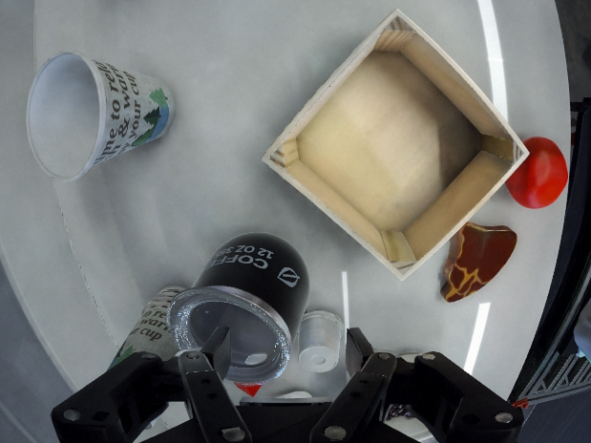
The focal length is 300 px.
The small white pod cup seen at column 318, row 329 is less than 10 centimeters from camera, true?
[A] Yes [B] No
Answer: [B]
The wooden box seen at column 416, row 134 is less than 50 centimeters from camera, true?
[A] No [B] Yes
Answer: [B]
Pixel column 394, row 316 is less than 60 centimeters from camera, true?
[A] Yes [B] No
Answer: [A]
